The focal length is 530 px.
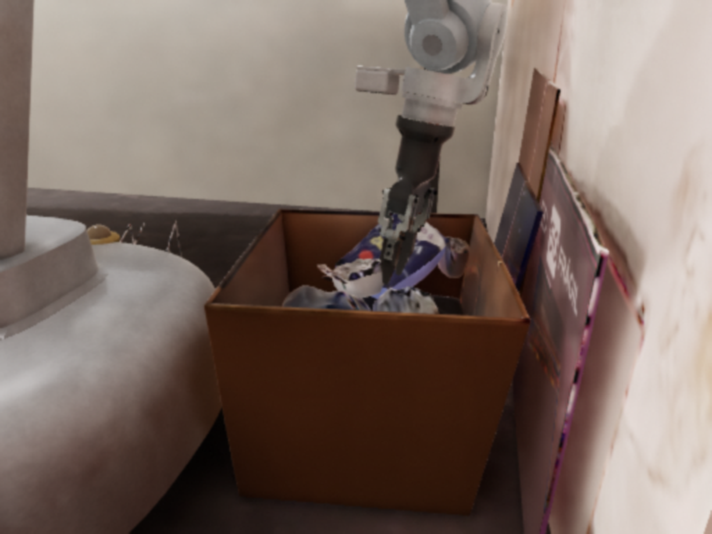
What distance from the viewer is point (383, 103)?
177.6 cm

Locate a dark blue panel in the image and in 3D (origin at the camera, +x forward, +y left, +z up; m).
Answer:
(519,198), at (0.916, -0.282, 0.119)

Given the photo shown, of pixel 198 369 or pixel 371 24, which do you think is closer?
pixel 198 369

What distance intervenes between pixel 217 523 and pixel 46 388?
0.298 meters

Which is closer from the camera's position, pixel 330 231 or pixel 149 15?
pixel 330 231

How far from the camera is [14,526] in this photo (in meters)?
0.475

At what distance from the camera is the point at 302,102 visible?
72.28 inches

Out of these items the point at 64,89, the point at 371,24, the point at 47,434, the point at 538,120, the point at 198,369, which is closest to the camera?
the point at 47,434

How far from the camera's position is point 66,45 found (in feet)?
6.410

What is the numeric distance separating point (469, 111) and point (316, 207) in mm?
637

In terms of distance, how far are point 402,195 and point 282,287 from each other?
0.395 m

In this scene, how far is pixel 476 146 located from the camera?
1761 millimetres

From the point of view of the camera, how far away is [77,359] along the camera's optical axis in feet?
1.826

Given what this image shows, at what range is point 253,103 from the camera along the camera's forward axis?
1.877m

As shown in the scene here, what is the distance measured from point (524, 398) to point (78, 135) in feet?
6.593

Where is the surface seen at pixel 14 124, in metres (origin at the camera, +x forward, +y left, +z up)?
(0.589, 0.380, 0.159)

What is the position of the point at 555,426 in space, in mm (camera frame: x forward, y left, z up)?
(544, -205, -163)

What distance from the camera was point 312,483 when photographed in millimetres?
695
